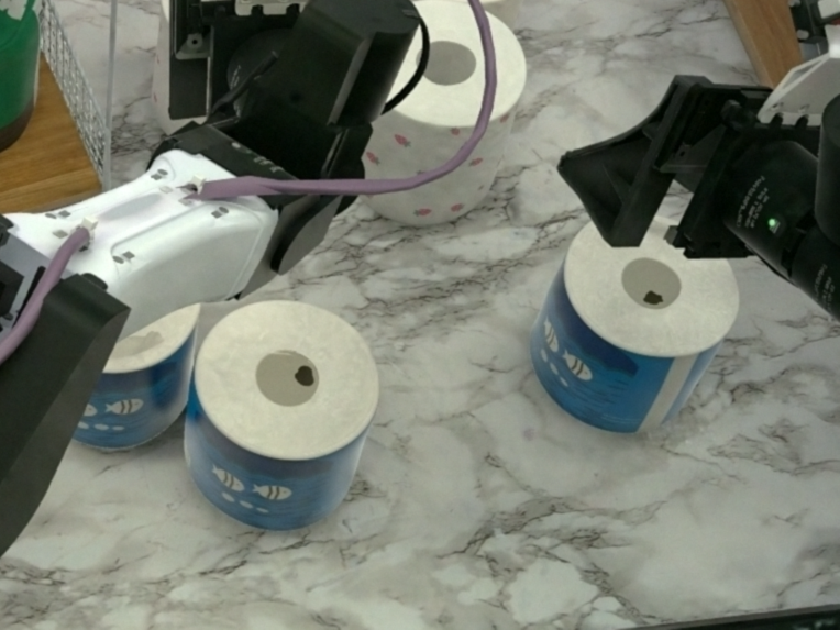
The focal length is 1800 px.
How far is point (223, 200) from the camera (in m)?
0.833
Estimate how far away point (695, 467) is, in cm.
119.6
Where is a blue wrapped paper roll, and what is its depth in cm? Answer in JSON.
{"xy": [265, 401], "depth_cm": 107.2}
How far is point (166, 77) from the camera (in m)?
1.248
